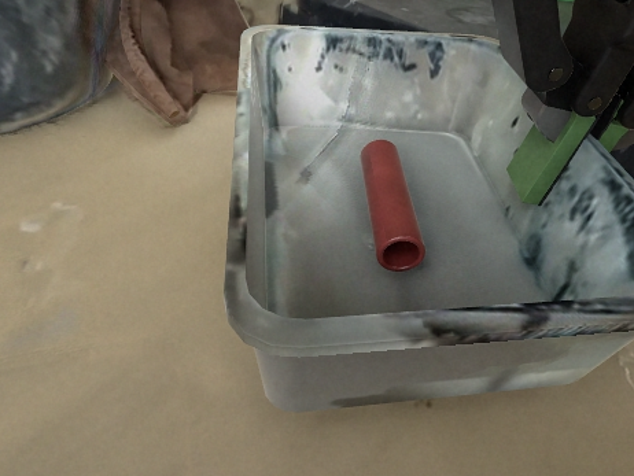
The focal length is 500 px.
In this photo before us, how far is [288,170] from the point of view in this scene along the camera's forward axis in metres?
0.23

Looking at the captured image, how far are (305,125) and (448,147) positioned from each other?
7.5 centimetres

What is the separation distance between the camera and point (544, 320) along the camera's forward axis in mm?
112

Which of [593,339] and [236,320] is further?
[593,339]

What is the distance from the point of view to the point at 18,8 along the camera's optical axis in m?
0.24

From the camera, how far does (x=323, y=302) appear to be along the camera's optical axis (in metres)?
0.17

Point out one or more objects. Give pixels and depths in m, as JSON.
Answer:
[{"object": "red tube", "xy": [395, 200], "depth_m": 0.190}, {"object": "brown rag", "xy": [179, 33], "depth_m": 0.352}]

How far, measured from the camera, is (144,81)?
12.05 inches

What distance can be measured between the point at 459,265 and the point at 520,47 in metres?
0.08

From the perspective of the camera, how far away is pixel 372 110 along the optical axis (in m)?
0.26

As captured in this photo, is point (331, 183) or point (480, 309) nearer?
point (480, 309)

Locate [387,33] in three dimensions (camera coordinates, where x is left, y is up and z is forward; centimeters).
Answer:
(-3.5, 10.1, 24.2)

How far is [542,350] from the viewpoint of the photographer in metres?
0.13

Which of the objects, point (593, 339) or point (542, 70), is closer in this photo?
point (593, 339)

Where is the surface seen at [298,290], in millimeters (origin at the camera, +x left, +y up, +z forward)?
(7, -18, 176)

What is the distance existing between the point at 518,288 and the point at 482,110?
10.8 cm

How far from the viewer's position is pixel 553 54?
15.2cm

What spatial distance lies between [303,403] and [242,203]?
0.06 m
